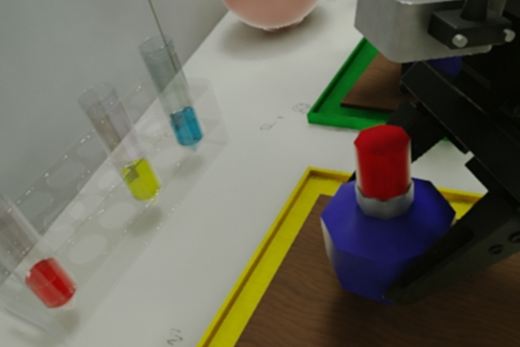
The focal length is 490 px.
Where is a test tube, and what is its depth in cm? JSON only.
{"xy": [105, 101], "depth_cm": 35.1}
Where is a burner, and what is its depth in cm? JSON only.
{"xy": [357, 226], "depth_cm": 24.8}
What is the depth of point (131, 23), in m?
0.545
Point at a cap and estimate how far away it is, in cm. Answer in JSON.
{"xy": [387, 174], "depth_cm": 22.6}
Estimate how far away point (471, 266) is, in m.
0.223
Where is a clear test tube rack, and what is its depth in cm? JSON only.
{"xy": [118, 240], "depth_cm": 37.1}
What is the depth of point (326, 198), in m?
0.376
